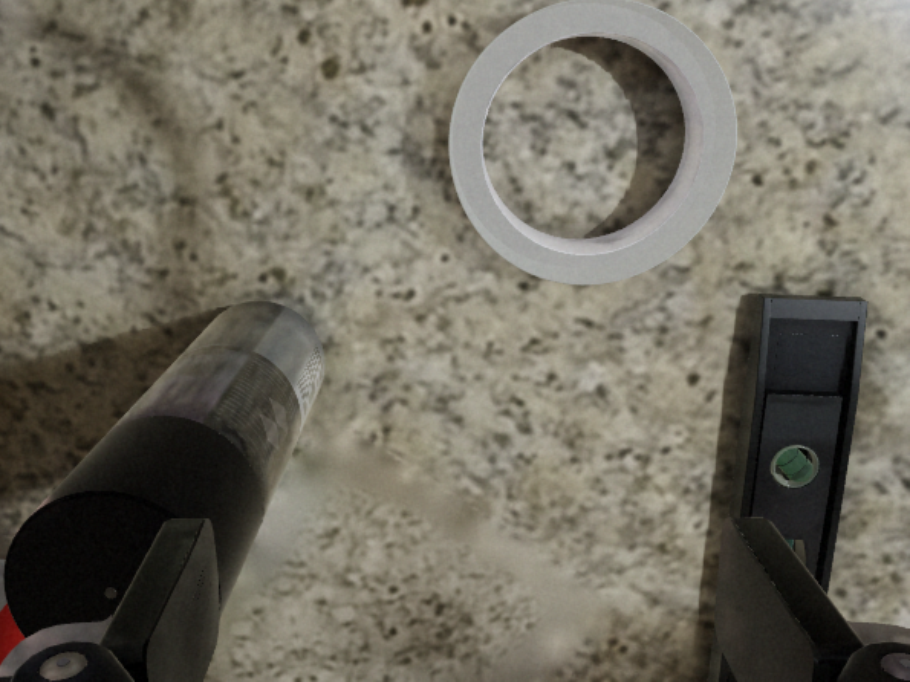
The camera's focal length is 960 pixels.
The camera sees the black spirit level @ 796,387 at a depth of 37 cm.
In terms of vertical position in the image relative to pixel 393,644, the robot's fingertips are further up.
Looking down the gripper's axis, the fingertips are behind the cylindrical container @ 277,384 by 15 cm.
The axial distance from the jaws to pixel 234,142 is 22 cm.
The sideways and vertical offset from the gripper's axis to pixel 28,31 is 15 cm to the left and 9 cm up.
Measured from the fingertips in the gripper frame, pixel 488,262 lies 2 cm to the right, 0 cm up and 22 cm forward.
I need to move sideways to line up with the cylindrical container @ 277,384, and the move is 5 cm to the left.
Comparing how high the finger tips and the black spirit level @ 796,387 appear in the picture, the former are lower.
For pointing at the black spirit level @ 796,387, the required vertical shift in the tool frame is down.
